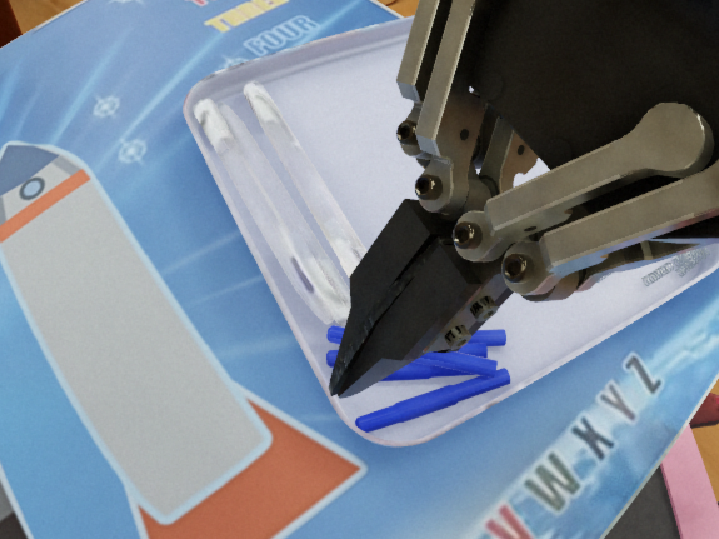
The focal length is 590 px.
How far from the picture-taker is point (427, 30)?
11.2cm

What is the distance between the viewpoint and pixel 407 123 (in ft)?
0.401

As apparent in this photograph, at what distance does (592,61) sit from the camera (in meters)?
0.092

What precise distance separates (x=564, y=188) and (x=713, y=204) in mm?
25

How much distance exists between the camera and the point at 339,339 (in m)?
0.200

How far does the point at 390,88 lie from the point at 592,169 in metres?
0.209

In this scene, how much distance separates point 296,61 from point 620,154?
223mm

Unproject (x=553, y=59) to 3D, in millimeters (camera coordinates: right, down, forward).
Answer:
(34, -38, 98)

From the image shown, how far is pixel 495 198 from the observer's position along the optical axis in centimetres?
10.1

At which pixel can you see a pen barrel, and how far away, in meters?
(331, 282), 0.210 meters

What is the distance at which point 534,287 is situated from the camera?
0.103 m

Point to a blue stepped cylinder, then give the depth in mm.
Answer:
(447, 399), 193 mm

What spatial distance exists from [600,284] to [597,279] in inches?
4.82

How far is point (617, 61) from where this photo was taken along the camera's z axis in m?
0.089

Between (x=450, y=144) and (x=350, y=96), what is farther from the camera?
(x=350, y=96)

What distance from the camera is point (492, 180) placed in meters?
0.130

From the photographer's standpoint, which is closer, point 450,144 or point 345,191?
point 450,144

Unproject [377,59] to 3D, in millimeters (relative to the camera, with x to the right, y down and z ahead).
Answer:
(8, -108, 293)

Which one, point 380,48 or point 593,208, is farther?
point 380,48
